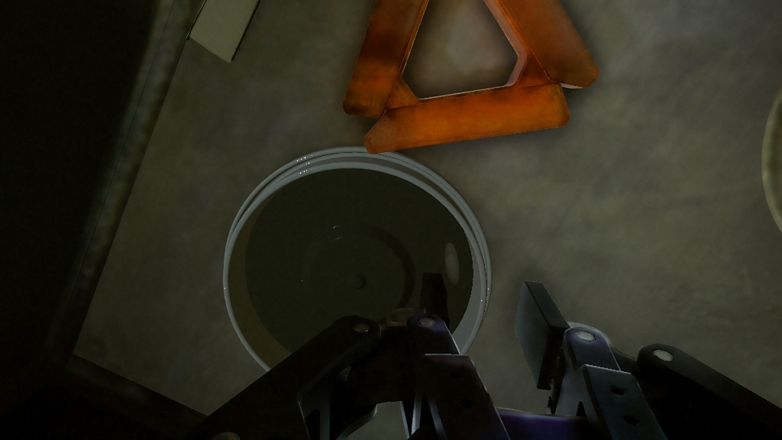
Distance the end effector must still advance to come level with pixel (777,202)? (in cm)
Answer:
1.9cm
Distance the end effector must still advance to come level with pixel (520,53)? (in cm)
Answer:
1.0cm
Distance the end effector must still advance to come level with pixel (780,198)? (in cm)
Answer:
1.8cm
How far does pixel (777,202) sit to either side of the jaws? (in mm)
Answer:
117mm to the right
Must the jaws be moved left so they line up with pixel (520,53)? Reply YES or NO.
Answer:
NO
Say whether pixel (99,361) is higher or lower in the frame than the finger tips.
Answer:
lower
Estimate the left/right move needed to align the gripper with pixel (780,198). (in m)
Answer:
0.117m to the right
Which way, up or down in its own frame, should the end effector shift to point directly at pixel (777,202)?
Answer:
up
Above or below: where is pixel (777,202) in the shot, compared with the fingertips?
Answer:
above
